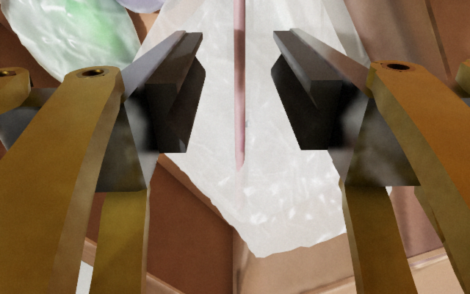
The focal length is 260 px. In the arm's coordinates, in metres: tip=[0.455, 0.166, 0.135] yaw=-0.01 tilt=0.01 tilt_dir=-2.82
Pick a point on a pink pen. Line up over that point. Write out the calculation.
Pink pen: pixel (240, 143)
Spot straight below the gripper: (237, 38)
Offset right in the image ≈ 0.002 m
Offset up in the image ≈ -0.075 m
Image right, in the arm's axes = (cos(yaw), sin(yaw)) = (cos(-0.01), sin(-0.01)) = (1.000, -0.010)
Image up, in the arm's axes = (-sin(yaw), cos(yaw)) = (0.010, 1.000)
Move = offset right × image right + offset up × image up = 0.002 × (1.000, -0.010) + (-0.075) × (0.010, 1.000) = (0.001, -0.075) m
Goal = tip + move = (0.455, 0.166) + (0.001, -0.075) = (0.456, 0.091) m
Length of the move = √(0.001² + (-0.075)²) = 0.075 m
Already lined up (within 0.02 m)? 0.075 ≥ 0.02, so no
